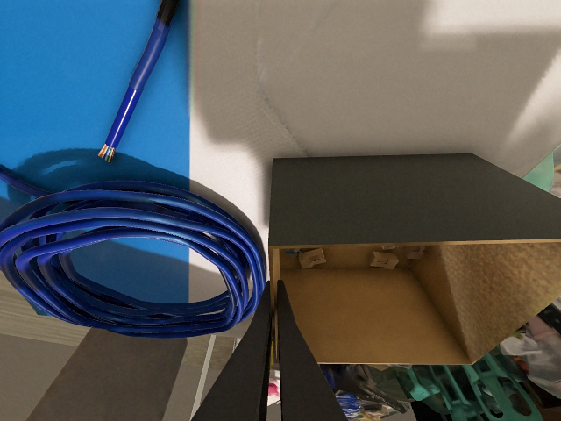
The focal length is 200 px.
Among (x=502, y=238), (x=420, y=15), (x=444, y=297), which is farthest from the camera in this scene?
(x=444, y=297)

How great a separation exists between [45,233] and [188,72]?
5.14 inches

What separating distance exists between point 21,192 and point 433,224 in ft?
0.850

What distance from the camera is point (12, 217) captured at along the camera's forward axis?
125 mm

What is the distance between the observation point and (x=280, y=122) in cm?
11.9

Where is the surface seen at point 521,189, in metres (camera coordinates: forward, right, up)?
(0.096, 0.113, 0.010)

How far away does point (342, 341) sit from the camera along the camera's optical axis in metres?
0.146

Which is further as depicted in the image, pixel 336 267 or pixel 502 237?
pixel 336 267

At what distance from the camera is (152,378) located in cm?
34.1

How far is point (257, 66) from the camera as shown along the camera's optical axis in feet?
0.338

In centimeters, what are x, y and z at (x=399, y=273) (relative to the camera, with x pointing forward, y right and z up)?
(19.2, 11.1, -5.9)

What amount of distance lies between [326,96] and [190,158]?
91 millimetres

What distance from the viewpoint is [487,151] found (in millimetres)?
131

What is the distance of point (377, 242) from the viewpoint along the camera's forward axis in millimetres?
72

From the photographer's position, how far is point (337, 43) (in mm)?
98

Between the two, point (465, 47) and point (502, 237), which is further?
point (465, 47)

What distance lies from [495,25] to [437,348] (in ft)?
0.612
